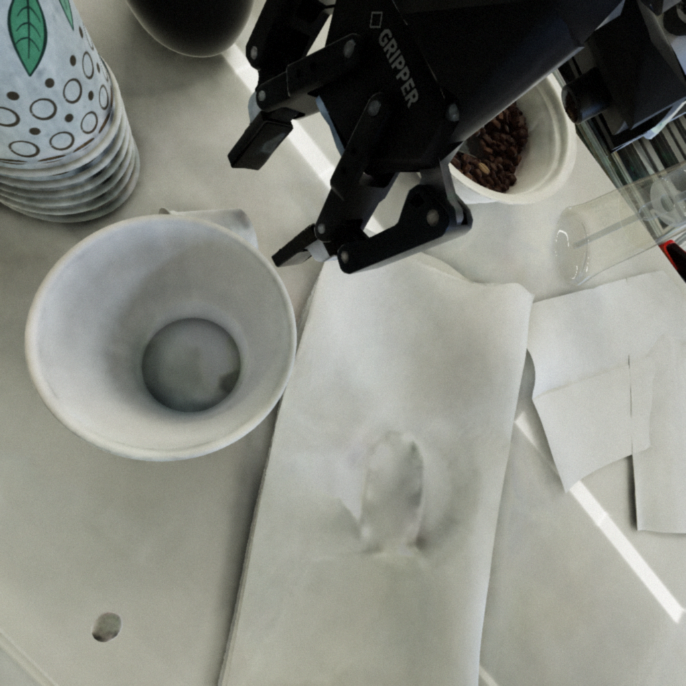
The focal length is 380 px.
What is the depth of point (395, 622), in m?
0.244
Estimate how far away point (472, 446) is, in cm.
28.6
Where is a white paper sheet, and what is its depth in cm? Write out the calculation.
Location: (563, 348)
Opposite edges: (592, 288), (636, 452)
Span in the image = √((636 - 592)² + (452 - 288)²) = 170 px
True span ≈ 15.5 cm
Depth = focal length × true span / span in the image = 380 × 15.5 / 170 = 34.6 cm
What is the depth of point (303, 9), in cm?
18.6
